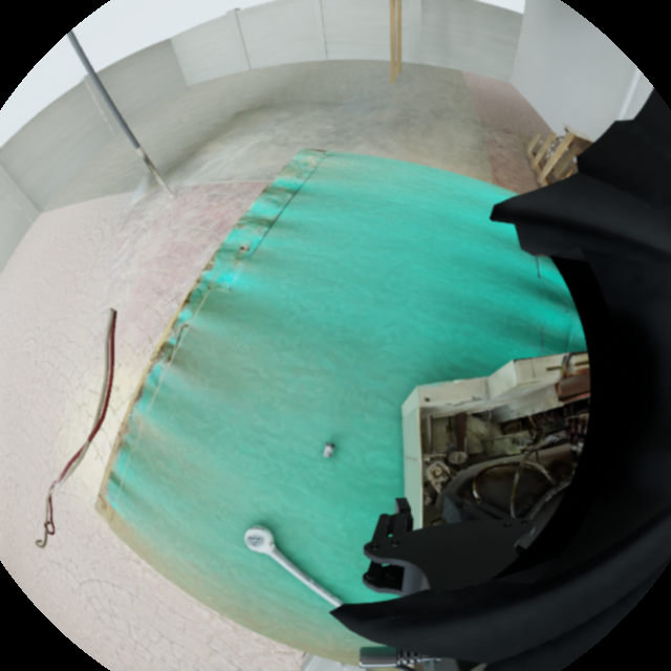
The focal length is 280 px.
As the crow flies, point (385, 521) to the white wrench @ (258, 541) is 22 centimetres.
As the crow flies, point (513, 218) to point (428, 484) is 32 centimetres.
As the crow flies, point (469, 478) to point (608, 245) is 26 centimetres.
As the crow flies, point (496, 482) to point (500, 432) is 11 centimetres.
Of the white wrench @ (258, 541) and point (608, 245), the camera is farther from the white wrench @ (258, 541).
When point (428, 484) and point (513, 218) are compared by camera distance, the farther is point (428, 484).
Compared with point (385, 521), point (469, 478) is farther from the lens by 7 centimetres.
